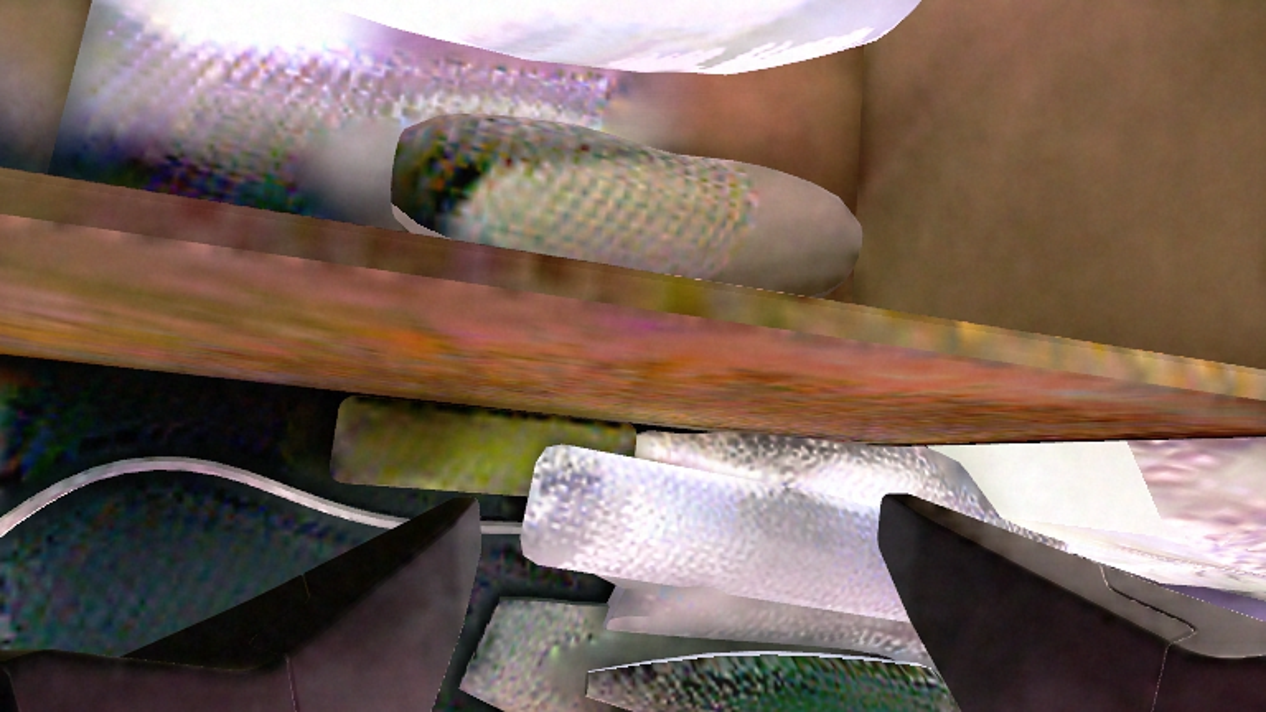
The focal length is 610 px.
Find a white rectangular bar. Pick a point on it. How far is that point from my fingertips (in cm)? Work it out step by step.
Where the fingertips would meet: at (680, 525), depth ≈ 10.8 cm
White rectangular bar: at (665, 528), depth ≈ 13.0 cm
Forward = object depth − fingertip depth = 13.0 − 10.8 = 2.2 cm
Right of the fingertips ≈ -0.2 cm
Down from the fingertips ≈ 0.7 cm
Total distance = √(forward² + right² + down²) = √(2.2² + (-0.2)² + 0.7²) = 2.3 cm
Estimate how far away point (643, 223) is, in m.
0.115
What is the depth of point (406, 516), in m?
0.140
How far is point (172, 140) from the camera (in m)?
0.135
